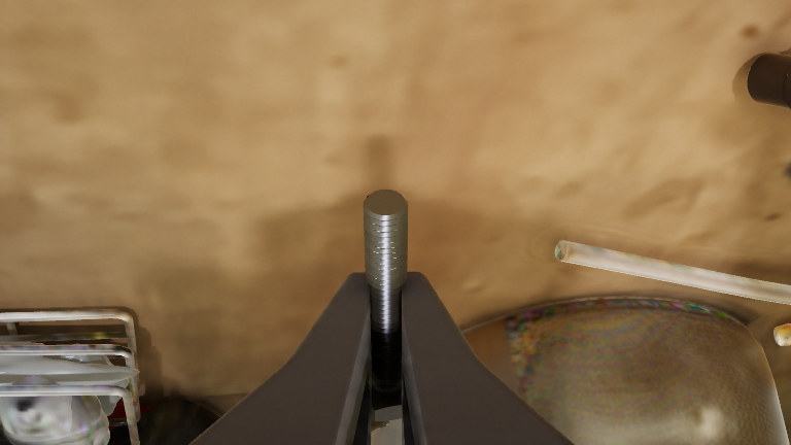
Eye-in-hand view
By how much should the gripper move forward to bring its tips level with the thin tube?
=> 3.1 in
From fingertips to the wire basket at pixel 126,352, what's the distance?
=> 4.3 in
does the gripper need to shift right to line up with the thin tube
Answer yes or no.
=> yes
